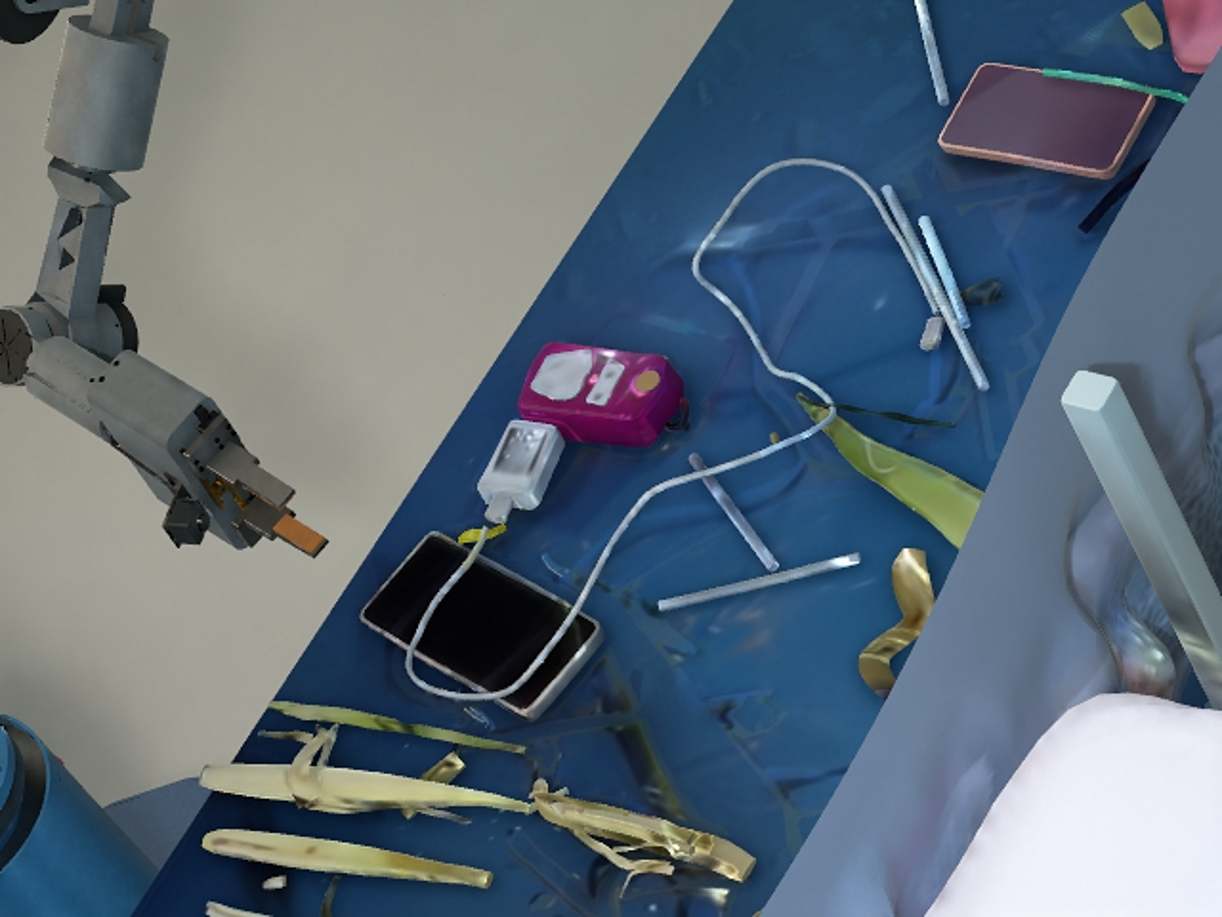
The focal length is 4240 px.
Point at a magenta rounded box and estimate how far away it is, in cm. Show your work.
Pixel: (610, 415)
Endpoints: (523, 386), (689, 407)
Span in the image = √((689 - 523)² + (407 - 386)²) = 167 px
Actual span ≈ 11.4 cm
Depth = focal length × actual span / span in the image = 4240 × 11.4 / 167 = 289.4 cm
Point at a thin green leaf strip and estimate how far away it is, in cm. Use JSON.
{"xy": [382, 725], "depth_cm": 268.3}
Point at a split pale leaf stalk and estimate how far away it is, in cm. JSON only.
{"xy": [594, 824], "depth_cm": 255.0}
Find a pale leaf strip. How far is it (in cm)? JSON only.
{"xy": [260, 851], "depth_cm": 265.2}
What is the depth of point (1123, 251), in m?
2.28
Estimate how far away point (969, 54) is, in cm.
284.8
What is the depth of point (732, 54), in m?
2.94
